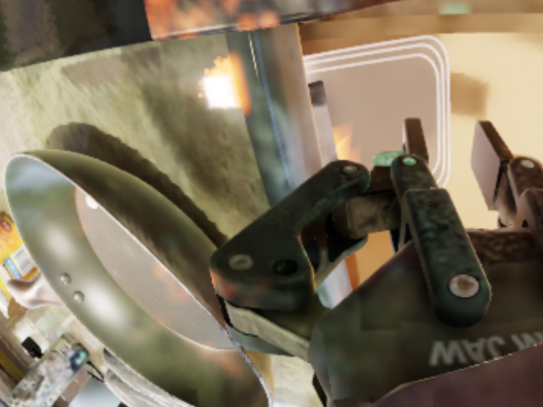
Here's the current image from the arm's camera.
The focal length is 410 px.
What distance is the tall silver can at 44,374 from the camera at?
[a] 31.3 centimetres
[b] 52.2 centimetres
Answer:
b
I need to know which is nearer the camera, the point at 54,406 or the point at 206,395.
[a] the point at 54,406
[b] the point at 206,395
Answer:
b
What is the depth value of the frying pan at 165,331?
[a] 29.8 centimetres
[b] 19.5 centimetres
Answer:
a
Measure how far the tall silver can at 44,374 and the frying pan at 165,331 are from each other.
[a] 22.9 centimetres
[b] 107.3 centimetres
[c] 64.1 centimetres
[d] 38.3 centimetres
Answer:
d
